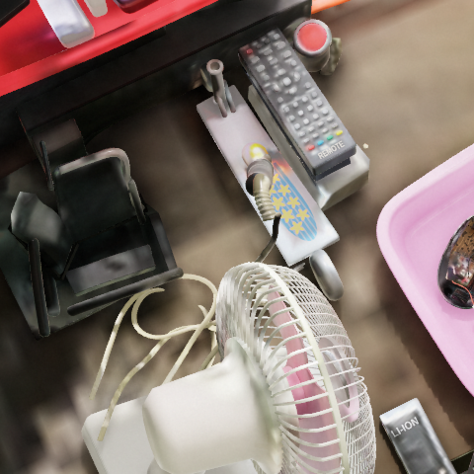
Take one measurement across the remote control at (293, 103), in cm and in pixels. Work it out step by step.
Real span ~ 4.5 cm
Edge pixels: (274, 116), (317, 87)
Span in pixels = sqrt((317 - 274)**2 + (116 - 87)**2) = 52 px
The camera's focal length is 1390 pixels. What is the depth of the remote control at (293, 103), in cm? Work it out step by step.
Depth = focal length * real span / span in pixels = 1390 * 4.5 / 52 = 120.3 cm
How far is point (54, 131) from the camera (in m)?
1.208
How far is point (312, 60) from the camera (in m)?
1.226
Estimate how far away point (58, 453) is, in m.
1.196
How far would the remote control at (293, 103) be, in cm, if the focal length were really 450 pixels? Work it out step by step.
Depth = focal length * real span / span in pixels = 450 * 4.5 / 52 = 38.9 cm
